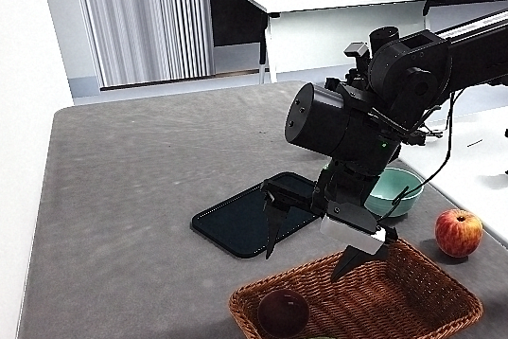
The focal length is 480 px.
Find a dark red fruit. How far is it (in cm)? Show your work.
Pixel: (282, 319)
Edge pixels: (257, 313), (310, 313)
Span in pixels = 310 - 257 = 53 px
Real span ~ 6.9 cm
Depth = focal length * real span / span in pixels = 480 * 6.9 / 53 = 62.5 cm
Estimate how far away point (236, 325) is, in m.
0.68
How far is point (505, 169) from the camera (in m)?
1.03
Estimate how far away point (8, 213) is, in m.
0.76
